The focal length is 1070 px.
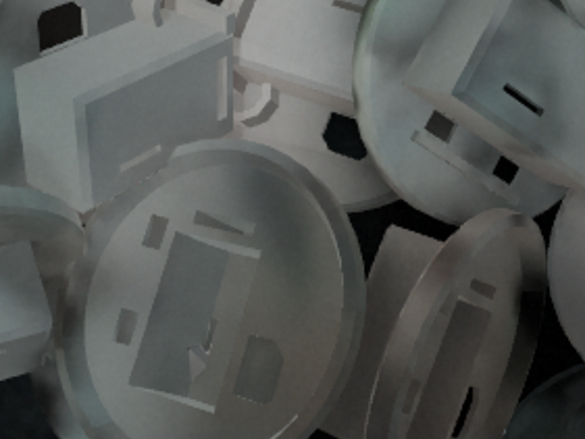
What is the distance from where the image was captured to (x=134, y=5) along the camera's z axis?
4.25 inches

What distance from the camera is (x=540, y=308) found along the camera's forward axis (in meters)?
0.117

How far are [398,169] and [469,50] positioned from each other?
1.4 cm

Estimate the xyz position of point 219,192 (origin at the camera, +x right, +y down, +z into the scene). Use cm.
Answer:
(-0.7, -0.3, 10.7)

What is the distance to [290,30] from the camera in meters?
0.110

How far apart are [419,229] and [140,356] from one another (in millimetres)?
35

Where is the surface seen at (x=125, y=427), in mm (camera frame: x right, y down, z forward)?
(-16, 20, 105)

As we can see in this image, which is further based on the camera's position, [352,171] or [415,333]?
[352,171]

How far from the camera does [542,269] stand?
0.114m

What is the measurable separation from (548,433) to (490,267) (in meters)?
0.024

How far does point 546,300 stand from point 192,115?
4.6 centimetres

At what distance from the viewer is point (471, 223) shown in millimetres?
99

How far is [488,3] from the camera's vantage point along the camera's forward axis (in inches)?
3.77

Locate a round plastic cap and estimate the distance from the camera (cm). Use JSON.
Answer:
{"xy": [506, 30], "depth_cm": 9.5}

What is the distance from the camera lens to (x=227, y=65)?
0.110m

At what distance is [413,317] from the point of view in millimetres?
93
